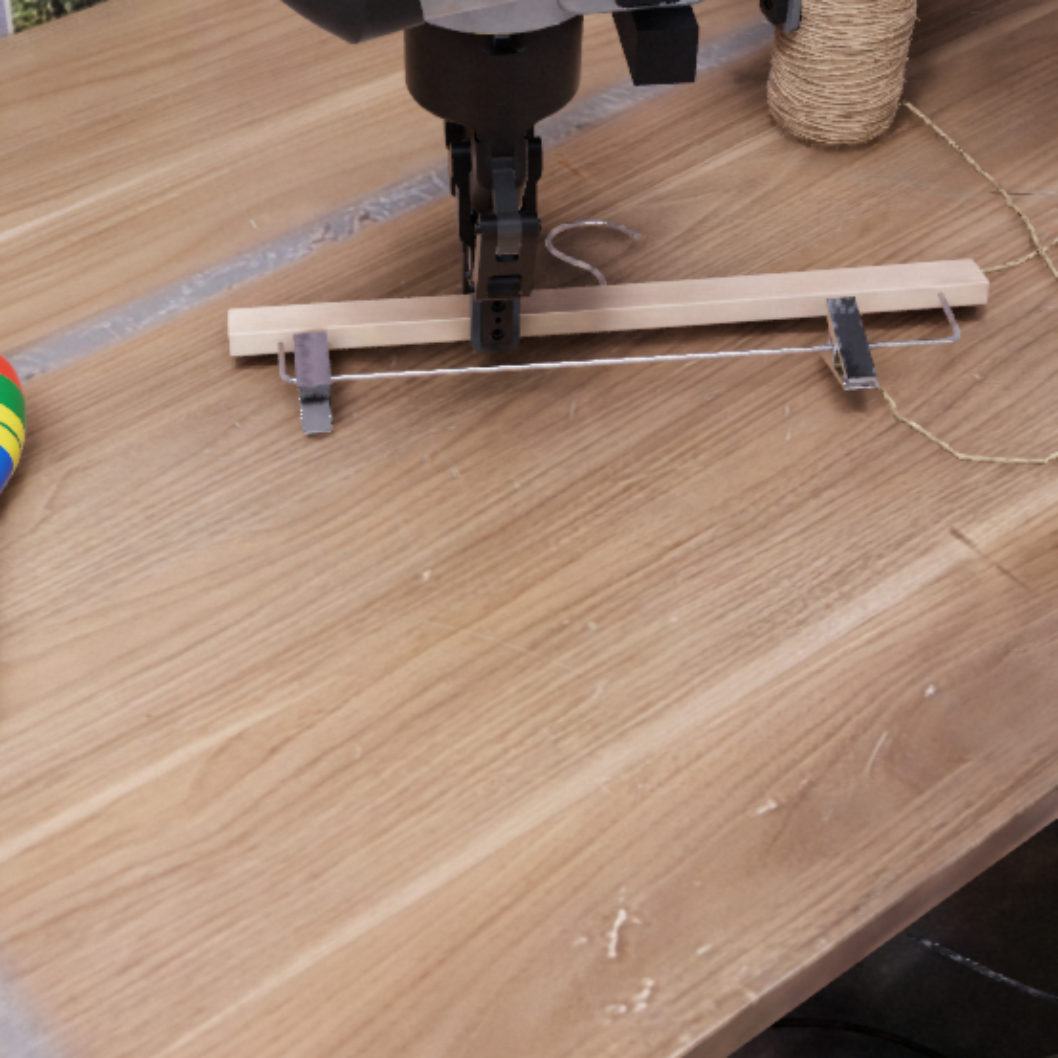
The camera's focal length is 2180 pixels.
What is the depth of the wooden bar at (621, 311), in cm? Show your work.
True size ≈ 35.2 cm
Edges: (229, 344), (988, 282)
Size in the image = √((988 - 229)² + (344 - 282)²) = 762 px
Depth = focal length × true size / size in the image = 2180 × 35.2 / 762 = 100.7 cm
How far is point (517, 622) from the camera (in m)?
0.88
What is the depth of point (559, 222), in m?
1.09
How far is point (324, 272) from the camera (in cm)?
105.8
